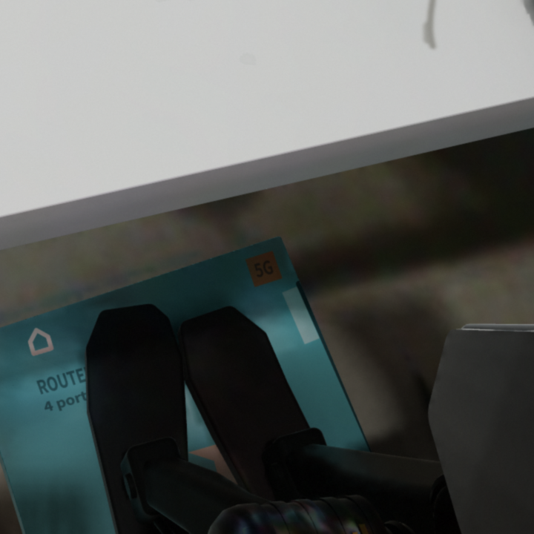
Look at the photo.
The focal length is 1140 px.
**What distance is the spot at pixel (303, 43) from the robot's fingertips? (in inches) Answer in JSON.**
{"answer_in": 10.8}

